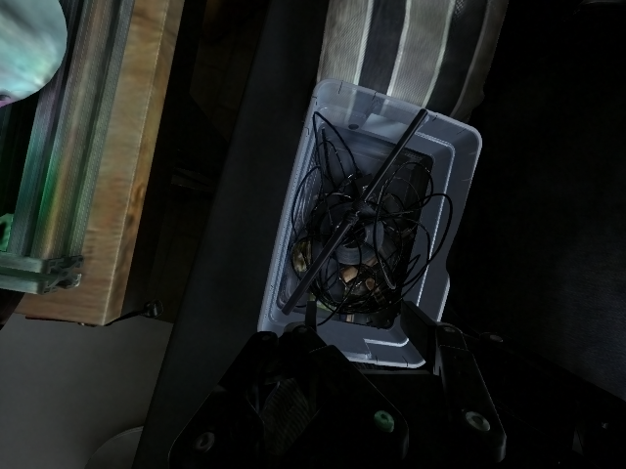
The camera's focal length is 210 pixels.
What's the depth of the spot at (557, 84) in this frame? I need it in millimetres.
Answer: 410 mm
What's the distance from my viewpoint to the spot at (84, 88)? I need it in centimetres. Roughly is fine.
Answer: 21 cm
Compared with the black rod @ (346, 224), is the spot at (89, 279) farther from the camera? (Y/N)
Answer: N
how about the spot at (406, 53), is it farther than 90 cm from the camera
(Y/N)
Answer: N
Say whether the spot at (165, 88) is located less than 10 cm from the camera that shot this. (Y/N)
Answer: N
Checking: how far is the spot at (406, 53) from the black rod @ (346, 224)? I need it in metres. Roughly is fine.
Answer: 0.38 m
